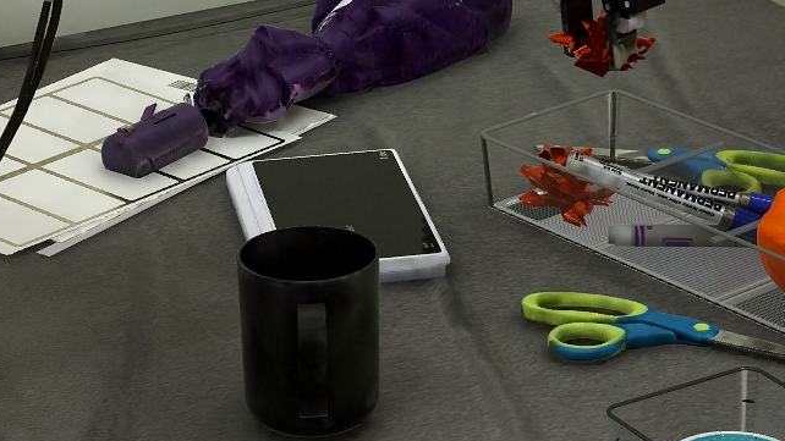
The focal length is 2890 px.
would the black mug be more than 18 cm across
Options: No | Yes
No
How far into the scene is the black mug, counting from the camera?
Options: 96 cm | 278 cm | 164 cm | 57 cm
164 cm
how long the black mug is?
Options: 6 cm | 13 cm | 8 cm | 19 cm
13 cm
